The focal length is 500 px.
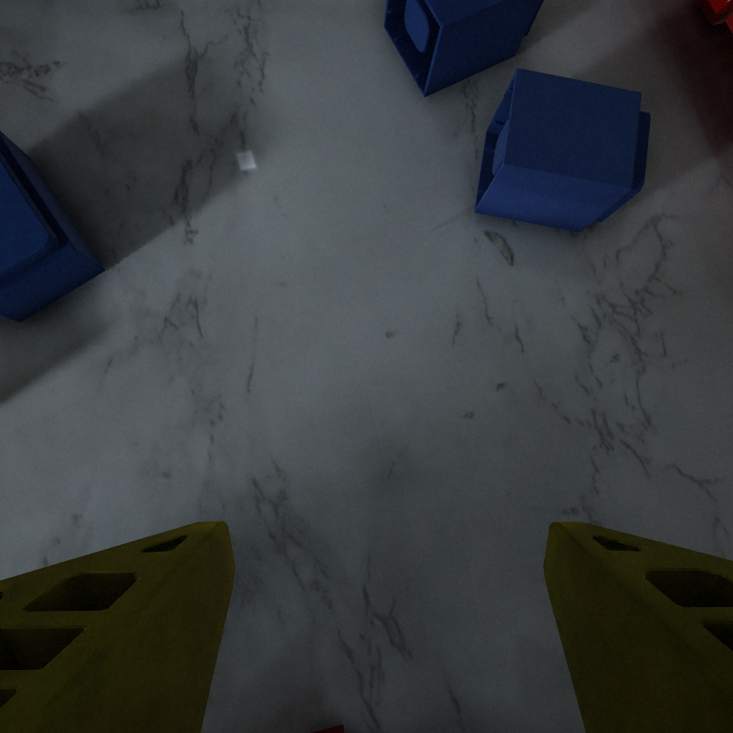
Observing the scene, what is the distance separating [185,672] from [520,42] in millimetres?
206

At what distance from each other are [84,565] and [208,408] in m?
0.089

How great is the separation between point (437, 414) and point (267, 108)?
0.122m

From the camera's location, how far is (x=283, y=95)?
175mm

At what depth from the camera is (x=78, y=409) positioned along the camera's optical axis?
0.157m

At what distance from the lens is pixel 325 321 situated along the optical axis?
6.50 inches

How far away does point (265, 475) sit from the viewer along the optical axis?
6.20 inches

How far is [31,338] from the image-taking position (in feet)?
0.523

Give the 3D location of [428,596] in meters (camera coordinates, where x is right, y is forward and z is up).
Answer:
(0.019, 0.155, -0.072)

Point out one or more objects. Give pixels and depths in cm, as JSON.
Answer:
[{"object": "blue toy brick", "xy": [597, 158], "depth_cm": 14.4}]

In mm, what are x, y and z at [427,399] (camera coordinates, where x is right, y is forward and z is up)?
(20, 164, -11)

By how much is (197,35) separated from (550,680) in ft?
0.808

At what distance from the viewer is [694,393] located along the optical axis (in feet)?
0.553

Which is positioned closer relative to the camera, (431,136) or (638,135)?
(638,135)

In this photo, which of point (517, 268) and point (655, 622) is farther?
point (517, 268)

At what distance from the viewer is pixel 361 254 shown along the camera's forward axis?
0.554 feet

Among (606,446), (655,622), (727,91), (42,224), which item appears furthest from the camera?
(727,91)

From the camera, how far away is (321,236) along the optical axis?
0.555 feet
